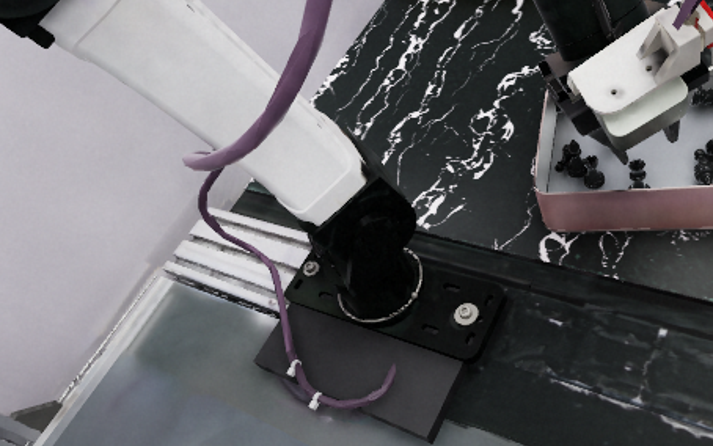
3D dist the spot at (537, 421) to the spot at (509, 325) (centimetres): 8.3
the spot at (164, 259) or the spot at (537, 421) farther away: spot at (164, 259)
the spot at (98, 214) z-depth (centimetres): 63.7
closer: the spot at (11, 36) or the spot at (509, 325): spot at (509, 325)
lens-to-spot at (281, 358) distance (centimetres): 53.2
the spot at (35, 215) camera depth (centimetres): 59.3
